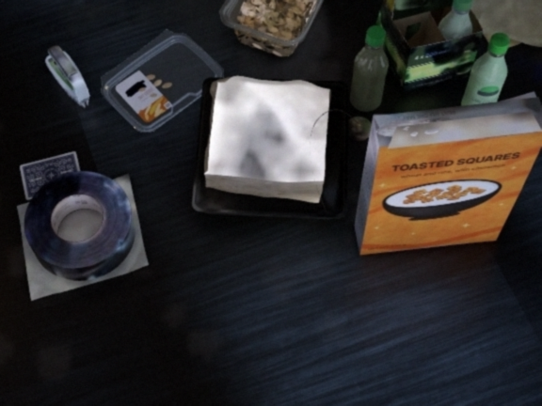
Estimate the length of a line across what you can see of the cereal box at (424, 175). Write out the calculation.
Real size ≈ 20.6 cm
Opposite edges: (361, 182), (533, 164)
Size in the image = √((533 − 361)² + (182 − 164)²) = 173 px
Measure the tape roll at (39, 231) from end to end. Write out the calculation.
Real size ≈ 16.1 cm
Opposite edges: (56, 176), (105, 274)
Size in the image = √((105 − 56)² + (274 − 176)²) = 110 px
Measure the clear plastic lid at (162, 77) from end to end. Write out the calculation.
Real size ≈ 17.2 cm
Opposite edges: (117, 111), (202, 48)
Size in the image = √((202 − 117)² + (111 − 48)²) = 106 px
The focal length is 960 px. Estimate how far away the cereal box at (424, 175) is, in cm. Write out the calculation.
Distance from the camera = focal length × real size ÷ size in the image = 960 × 20.6 ÷ 173 = 114.3 cm
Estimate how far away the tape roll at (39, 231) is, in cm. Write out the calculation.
Distance from the camera = focal length × real size ÷ size in the image = 960 × 16.1 ÷ 110 = 140.5 cm
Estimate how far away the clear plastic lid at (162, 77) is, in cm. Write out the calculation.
Distance from the camera = focal length × real size ÷ size in the image = 960 × 17.2 ÷ 106 = 155.8 cm
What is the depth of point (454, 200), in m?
1.22
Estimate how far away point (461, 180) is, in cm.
117.6
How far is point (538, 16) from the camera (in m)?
1.50
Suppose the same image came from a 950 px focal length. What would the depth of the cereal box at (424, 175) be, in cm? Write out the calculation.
Distance from the camera = focal length × real size ÷ size in the image = 950 × 20.6 ÷ 173 = 113.1 cm
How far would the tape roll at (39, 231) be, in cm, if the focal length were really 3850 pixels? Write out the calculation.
Distance from the camera = focal length × real size ÷ size in the image = 3850 × 16.1 ÷ 110 = 563.5 cm
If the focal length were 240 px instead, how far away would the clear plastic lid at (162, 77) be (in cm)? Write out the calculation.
Distance from the camera = focal length × real size ÷ size in the image = 240 × 17.2 ÷ 106 = 38.9 cm
